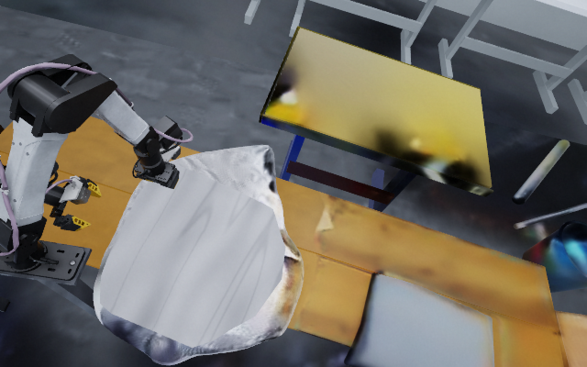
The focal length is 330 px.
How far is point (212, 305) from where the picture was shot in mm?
917

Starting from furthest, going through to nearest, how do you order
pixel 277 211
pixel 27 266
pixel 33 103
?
pixel 277 211, pixel 27 266, pixel 33 103

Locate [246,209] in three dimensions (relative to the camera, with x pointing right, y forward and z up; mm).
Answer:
(-149, 1041, -82)

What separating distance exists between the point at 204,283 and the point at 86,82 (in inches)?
23.27

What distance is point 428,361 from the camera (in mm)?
1039

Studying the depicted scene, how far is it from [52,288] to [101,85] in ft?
1.939

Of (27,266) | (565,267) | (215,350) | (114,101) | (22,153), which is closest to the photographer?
(22,153)

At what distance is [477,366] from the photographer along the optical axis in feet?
3.478

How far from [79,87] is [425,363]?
115.5 cm

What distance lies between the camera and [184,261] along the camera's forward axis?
0.928 meters

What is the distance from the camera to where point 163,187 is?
1020mm

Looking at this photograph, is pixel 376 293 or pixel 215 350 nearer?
pixel 215 350

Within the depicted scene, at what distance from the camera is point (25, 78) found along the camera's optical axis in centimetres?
51.0

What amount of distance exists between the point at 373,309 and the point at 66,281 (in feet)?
2.851

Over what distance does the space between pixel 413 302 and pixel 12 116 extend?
1.164 meters

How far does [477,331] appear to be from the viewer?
1120 mm

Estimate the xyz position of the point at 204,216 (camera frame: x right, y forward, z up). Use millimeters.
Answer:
(-269, 1006, -99)

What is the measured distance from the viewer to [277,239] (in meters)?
1.076

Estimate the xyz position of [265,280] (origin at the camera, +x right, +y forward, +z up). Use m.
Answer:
(-0.086, 1.014, -0.296)

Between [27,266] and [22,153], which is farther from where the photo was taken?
[27,266]

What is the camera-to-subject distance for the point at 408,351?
104.5 centimetres

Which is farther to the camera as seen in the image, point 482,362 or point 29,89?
point 482,362

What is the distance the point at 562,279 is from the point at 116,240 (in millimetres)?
2069
